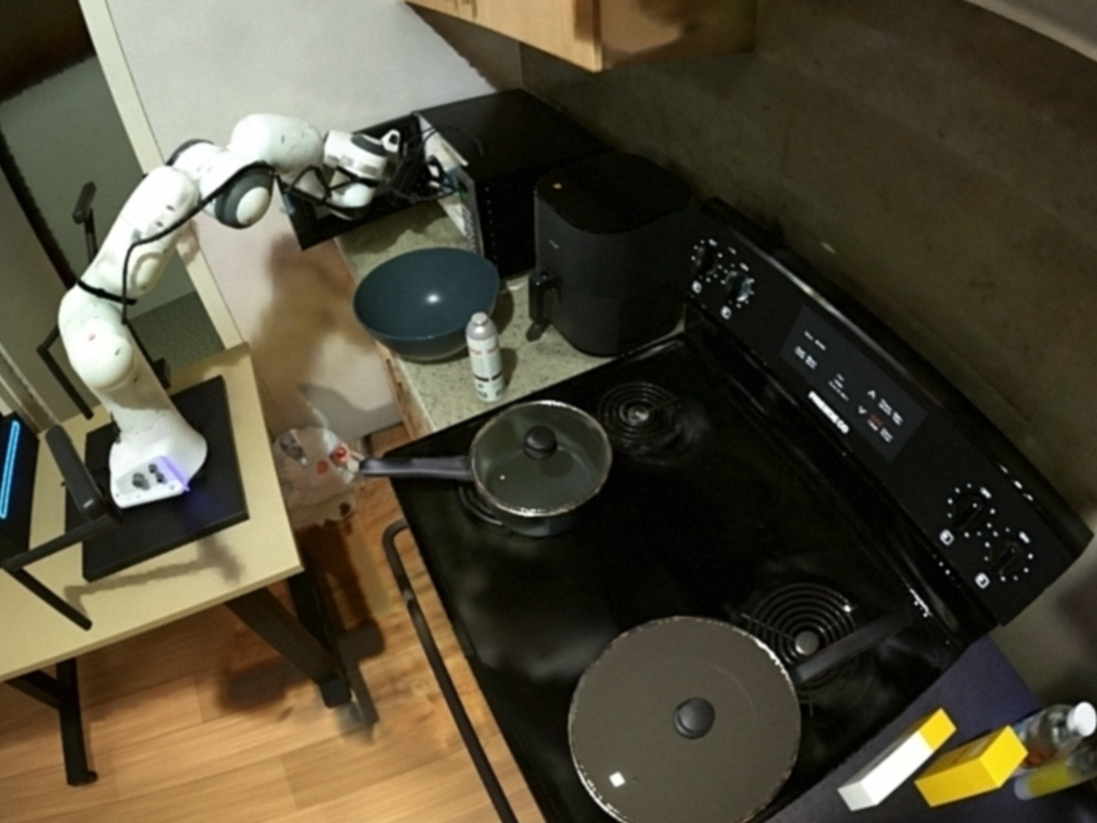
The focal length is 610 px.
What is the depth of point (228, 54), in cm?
116.8
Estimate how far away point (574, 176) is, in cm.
109.3
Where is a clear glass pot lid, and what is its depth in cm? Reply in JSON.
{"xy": [571, 454], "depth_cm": 81.8}
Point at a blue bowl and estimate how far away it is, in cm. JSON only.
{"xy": [433, 287], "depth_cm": 130.8}
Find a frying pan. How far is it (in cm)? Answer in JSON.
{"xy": [823, 660], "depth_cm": 62.8}
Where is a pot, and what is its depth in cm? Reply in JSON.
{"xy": [448, 464], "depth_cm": 85.8}
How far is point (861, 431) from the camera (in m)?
0.713
